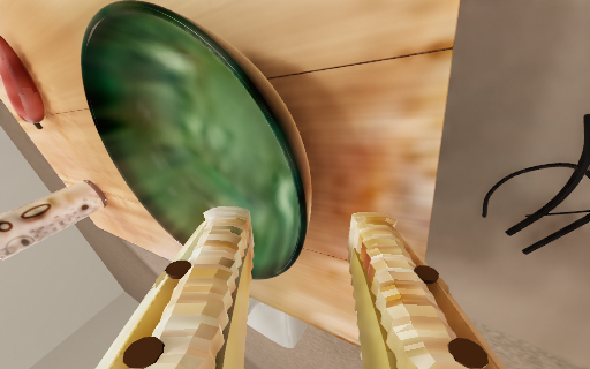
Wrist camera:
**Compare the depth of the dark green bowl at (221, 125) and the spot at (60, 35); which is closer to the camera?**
the dark green bowl at (221, 125)

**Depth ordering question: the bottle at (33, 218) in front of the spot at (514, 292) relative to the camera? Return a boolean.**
true

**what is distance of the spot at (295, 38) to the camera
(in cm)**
approximately 13.2 centimeters

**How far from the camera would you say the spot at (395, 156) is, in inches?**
approximately 5.4 inches

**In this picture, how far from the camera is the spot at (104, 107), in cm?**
approximately 17.7 centimeters

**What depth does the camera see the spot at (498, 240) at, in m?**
approximately 0.570 meters

